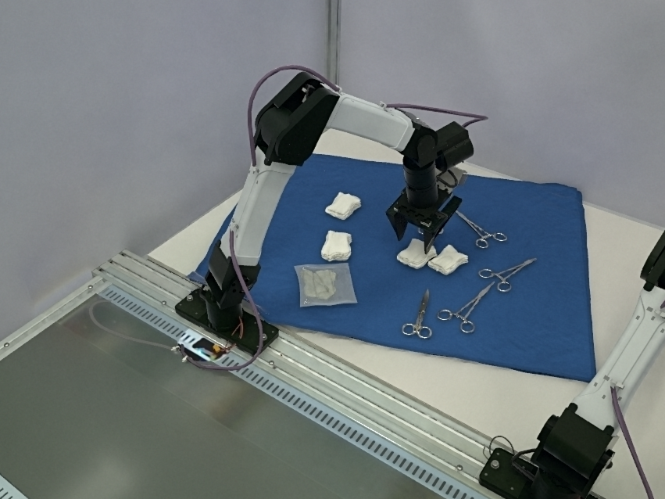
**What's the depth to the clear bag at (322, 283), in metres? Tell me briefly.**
The estimated depth of the clear bag at (322, 283) from the camera is 1.30 m.

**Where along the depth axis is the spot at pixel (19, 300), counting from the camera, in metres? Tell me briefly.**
From the viewpoint of this photo, the spot at pixel (19, 300) is 1.21 m away.

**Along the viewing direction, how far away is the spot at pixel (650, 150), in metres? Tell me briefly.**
Seen from the camera, the spot at pixel (650, 150) lies at a depth of 1.44 m.

